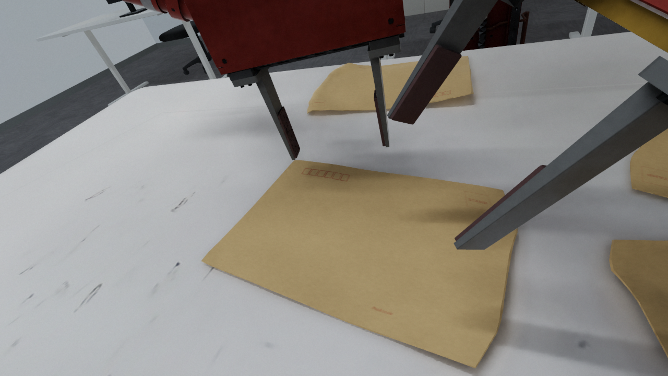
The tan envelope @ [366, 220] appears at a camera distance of 29 centimetres.
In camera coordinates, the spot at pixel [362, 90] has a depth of 49 centimetres.
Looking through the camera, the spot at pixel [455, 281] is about 22 centimetres away.
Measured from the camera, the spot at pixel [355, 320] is 22 centimetres away.
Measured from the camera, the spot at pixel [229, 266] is 28 centimetres away.
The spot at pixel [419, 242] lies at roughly 25 centimetres from the camera.
